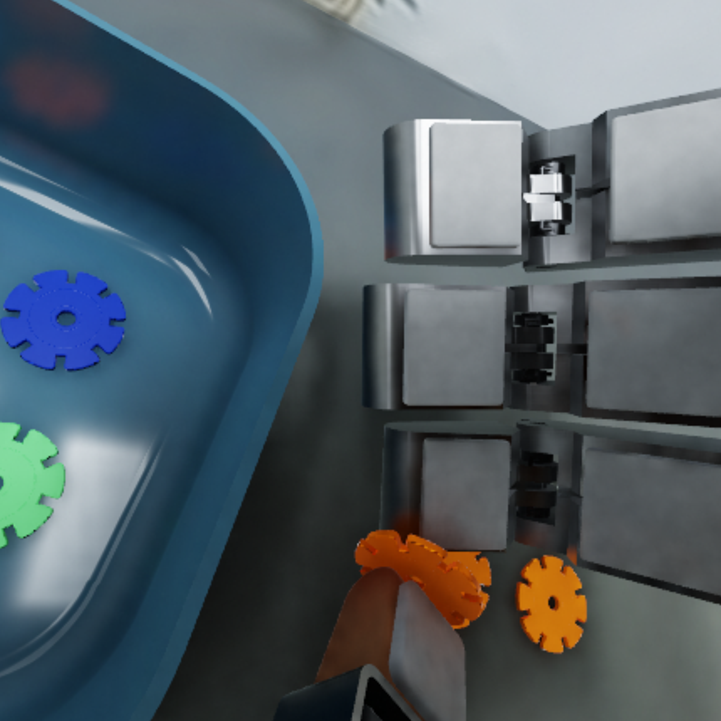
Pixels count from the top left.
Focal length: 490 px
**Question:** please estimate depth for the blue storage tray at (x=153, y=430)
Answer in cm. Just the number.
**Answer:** 14.6

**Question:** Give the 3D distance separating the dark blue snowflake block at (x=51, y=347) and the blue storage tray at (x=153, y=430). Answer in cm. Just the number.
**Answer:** 3.7

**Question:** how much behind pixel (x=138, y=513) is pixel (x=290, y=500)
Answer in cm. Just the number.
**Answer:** 2.2

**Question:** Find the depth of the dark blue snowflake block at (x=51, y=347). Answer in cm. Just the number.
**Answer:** 13.9

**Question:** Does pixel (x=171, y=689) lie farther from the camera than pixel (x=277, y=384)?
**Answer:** Yes.

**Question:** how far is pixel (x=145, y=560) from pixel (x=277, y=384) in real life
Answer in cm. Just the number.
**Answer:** 6.9

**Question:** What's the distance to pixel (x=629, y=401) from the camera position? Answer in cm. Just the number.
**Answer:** 10.6

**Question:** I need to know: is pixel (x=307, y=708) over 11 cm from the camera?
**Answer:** No.

